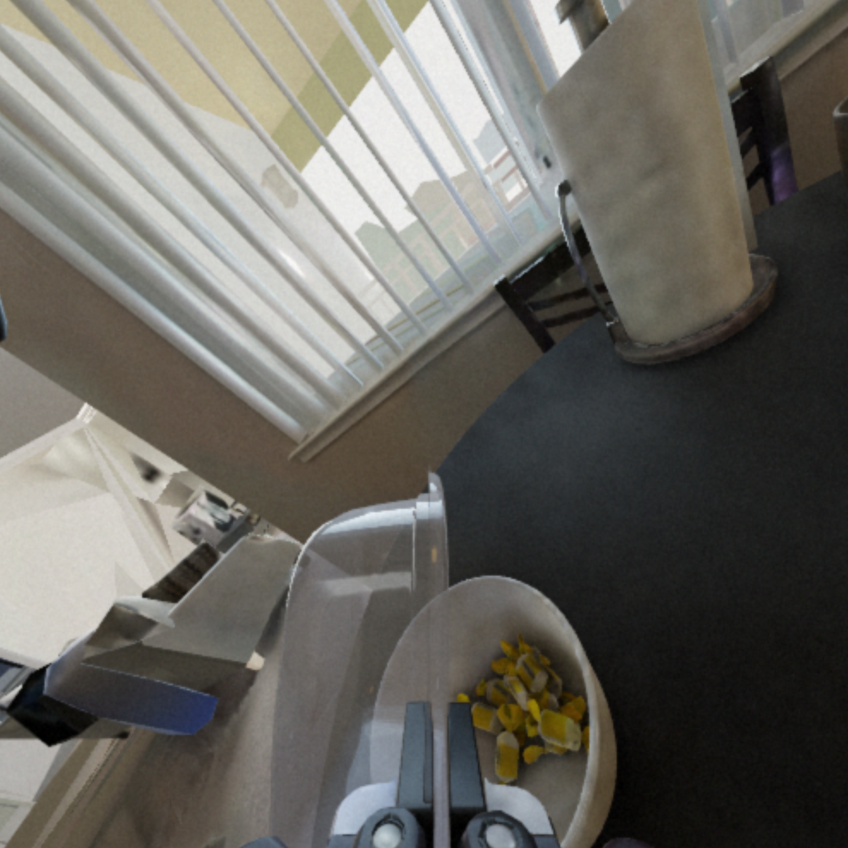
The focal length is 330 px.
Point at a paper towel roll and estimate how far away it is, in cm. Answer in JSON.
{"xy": [663, 179], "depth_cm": 29.8}
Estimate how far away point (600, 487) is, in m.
0.34
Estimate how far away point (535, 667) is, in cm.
22.9
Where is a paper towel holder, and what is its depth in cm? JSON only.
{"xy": [744, 316], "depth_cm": 34.7}
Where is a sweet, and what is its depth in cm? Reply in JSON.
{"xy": [528, 675], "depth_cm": 23.0}
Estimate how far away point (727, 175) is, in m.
0.30
